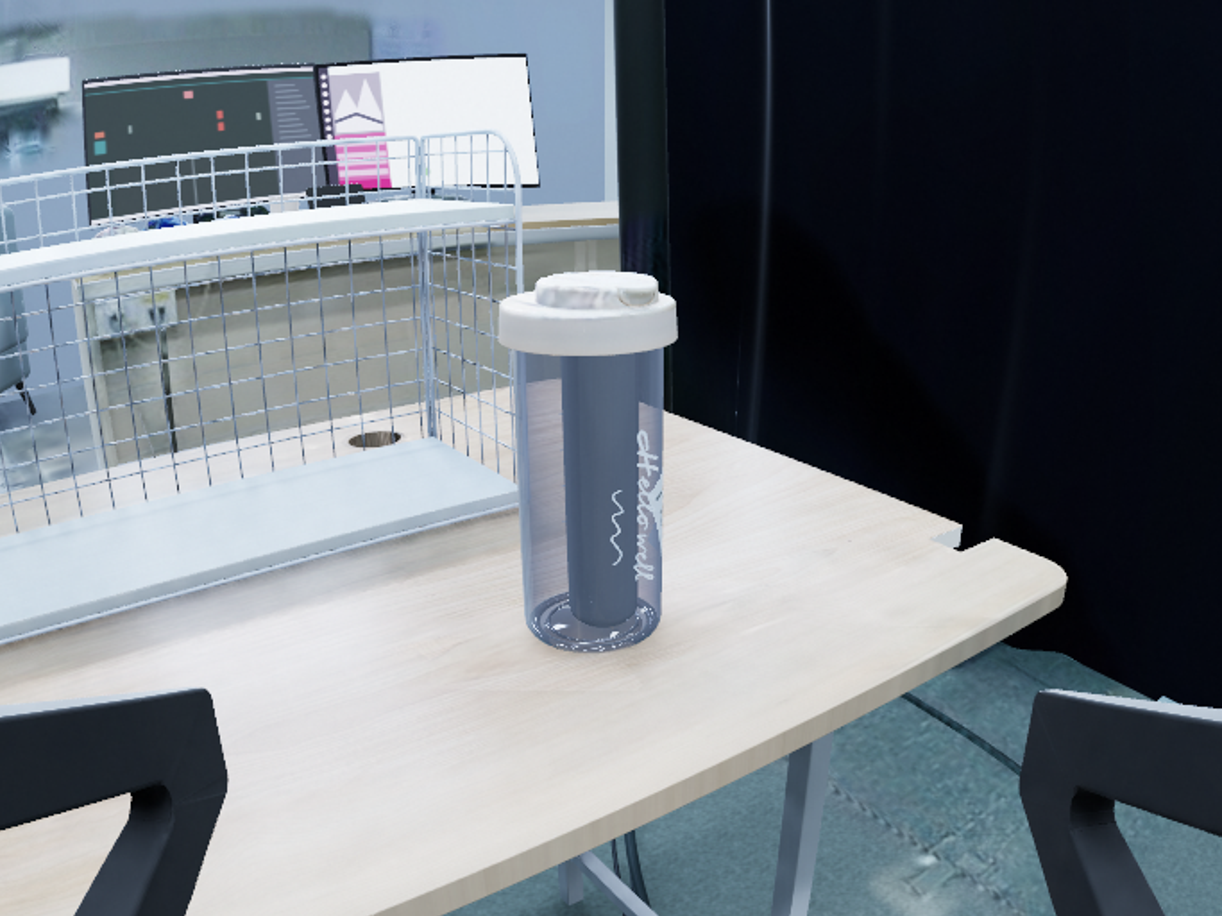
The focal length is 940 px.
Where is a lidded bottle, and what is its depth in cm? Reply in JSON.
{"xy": [585, 460], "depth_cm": 41.9}
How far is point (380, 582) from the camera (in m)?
0.535
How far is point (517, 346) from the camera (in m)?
0.404
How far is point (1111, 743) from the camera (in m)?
0.085
